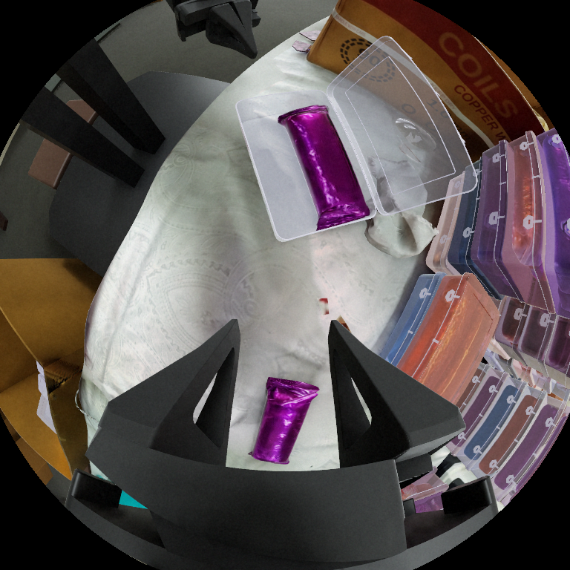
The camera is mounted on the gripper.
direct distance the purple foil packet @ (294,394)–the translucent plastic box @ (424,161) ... 26 cm
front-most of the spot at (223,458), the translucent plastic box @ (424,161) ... The spot at (223,458)
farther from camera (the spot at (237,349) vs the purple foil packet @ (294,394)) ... The purple foil packet @ (294,394)
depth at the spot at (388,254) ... 22 cm
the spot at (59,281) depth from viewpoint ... 37 cm
